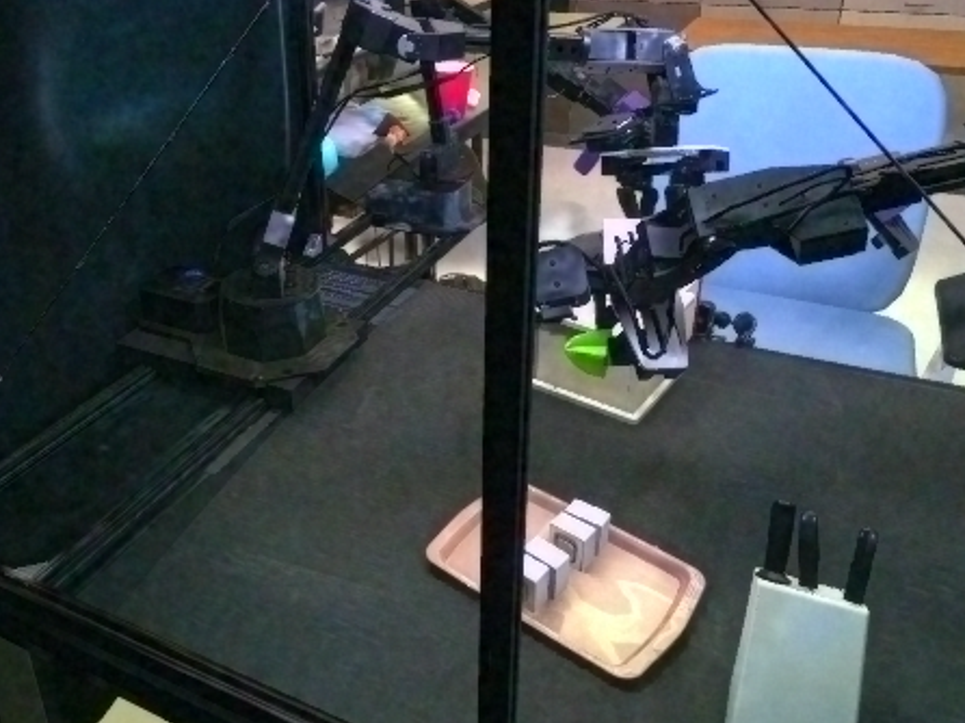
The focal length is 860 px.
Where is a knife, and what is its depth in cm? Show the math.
Location: (868, 550)
Opposite edges: (851, 601), (871, 528)
Size in the image = sqrt((871 - 851)**2 + (601 - 528)**2) = 76 px
Actual size ~ 5.0 cm
Distance = focal length * actual size / size in the image = 860 * 5.0 / 76 = 56.6 cm
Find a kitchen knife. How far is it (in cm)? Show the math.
Location: (805, 559)
Opposite edges: (809, 511), (809, 588)
Size in the image = 588 - 511 = 77 px
Actual size ~ 5.1 cm
Distance = focal length * actual size / size in the image = 860 * 5.1 / 77 = 57.0 cm
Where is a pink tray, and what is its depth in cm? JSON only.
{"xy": [637, 605], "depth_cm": 74.7}
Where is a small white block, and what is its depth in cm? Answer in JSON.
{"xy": [572, 540], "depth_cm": 77.5}
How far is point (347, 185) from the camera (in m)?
1.56
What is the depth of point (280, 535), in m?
0.84
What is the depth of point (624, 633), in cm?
72.0
